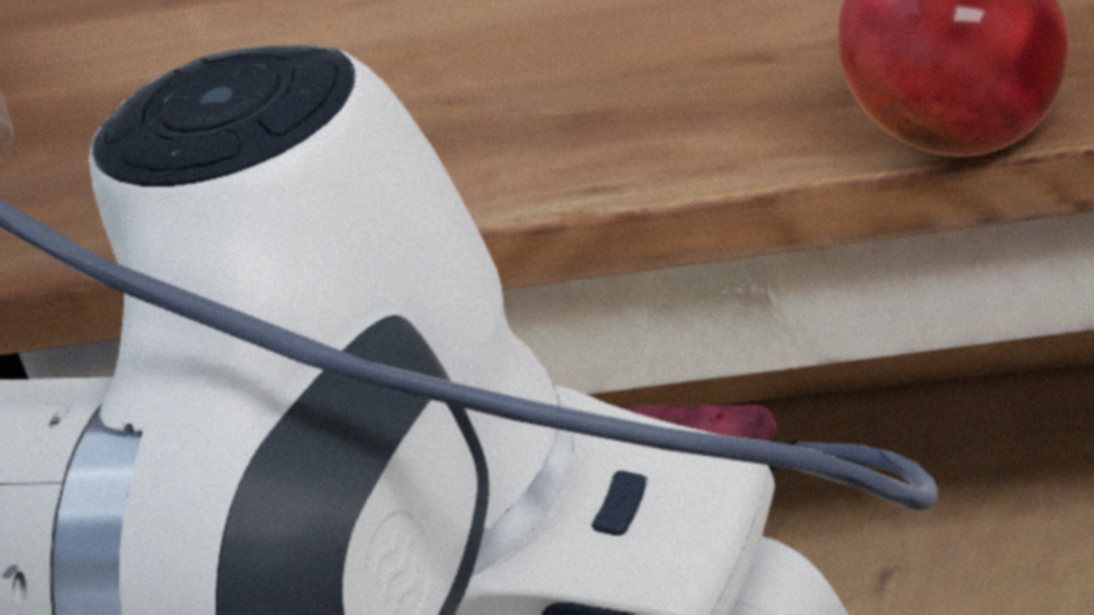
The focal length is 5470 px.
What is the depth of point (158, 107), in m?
1.378
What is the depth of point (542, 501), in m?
1.425
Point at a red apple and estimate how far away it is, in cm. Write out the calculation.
Pixel: (914, 60)
Opposite edges: (837, 42), (1067, 42)
Apparent span = 1067 - 837 = 230 px
True span ~ 7.8 cm
Depth = focal length * true span / apparent span = 5470 * 7.8 / 230 = 185.5 cm
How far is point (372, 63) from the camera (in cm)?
208.3
